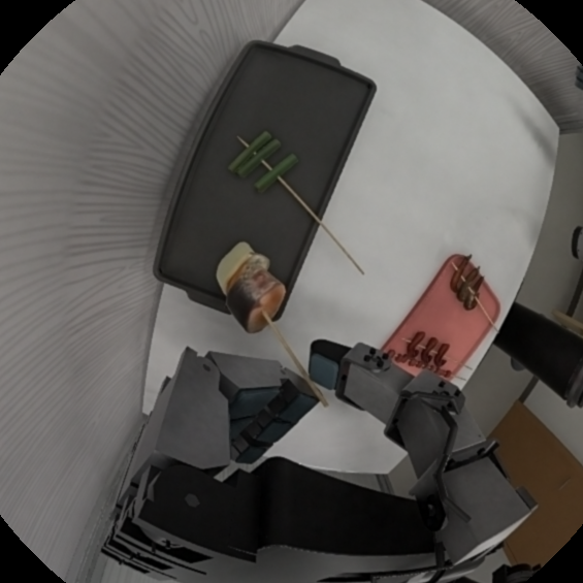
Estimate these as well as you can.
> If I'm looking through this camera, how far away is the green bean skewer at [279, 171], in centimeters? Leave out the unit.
27.7
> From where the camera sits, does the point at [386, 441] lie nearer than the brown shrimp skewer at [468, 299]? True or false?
False
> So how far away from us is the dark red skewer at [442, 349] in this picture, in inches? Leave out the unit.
16.7
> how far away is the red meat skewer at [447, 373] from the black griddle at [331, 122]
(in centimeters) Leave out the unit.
50.9
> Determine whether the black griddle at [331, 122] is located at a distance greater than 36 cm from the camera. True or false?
False
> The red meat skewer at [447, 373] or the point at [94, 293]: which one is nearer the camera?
point at [94, 293]
